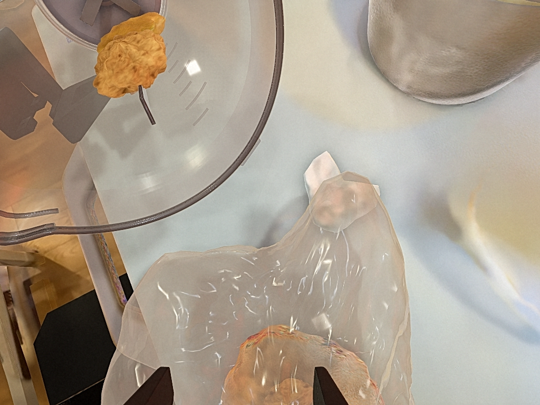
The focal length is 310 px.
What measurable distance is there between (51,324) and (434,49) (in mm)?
1081

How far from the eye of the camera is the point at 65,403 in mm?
478

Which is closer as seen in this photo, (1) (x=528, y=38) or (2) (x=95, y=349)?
(1) (x=528, y=38)

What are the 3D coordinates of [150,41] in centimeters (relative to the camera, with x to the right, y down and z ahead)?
(-7.3, -9.9, 18.8)

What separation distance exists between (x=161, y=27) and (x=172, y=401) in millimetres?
228

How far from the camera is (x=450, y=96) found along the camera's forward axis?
27.5 cm

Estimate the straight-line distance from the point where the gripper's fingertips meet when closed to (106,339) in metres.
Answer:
0.923

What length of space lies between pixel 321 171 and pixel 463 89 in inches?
5.44

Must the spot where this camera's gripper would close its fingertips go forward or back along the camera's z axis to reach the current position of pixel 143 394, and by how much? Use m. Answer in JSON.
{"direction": "back", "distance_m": 0.017}

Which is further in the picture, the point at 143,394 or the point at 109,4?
the point at 109,4

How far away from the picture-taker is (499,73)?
235 millimetres

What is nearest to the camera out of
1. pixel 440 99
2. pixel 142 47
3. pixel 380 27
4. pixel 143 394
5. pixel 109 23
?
pixel 143 394

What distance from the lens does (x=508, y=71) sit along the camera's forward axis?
0.770ft

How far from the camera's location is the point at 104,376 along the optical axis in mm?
823

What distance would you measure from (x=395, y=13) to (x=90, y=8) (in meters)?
0.217

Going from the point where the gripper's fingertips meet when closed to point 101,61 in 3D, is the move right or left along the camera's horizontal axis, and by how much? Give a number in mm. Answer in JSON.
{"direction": "left", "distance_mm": 95}

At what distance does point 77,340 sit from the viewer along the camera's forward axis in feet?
2.789

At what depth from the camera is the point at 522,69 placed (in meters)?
0.236

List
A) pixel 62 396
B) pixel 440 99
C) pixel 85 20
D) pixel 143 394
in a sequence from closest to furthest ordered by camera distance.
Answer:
pixel 143 394 → pixel 85 20 → pixel 440 99 → pixel 62 396

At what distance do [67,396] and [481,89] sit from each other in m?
1.104

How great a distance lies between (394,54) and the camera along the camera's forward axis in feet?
0.866

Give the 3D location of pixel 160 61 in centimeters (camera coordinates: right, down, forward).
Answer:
(-6.8, -8.8, 19.1)

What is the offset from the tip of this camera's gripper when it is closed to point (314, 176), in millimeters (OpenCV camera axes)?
(48, -80, 174)

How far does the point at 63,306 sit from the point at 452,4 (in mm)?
1069

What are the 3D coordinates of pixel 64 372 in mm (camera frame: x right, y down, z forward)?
(-560, 464, 834)

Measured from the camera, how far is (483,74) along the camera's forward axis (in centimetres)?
23.6

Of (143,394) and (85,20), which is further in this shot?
(85,20)
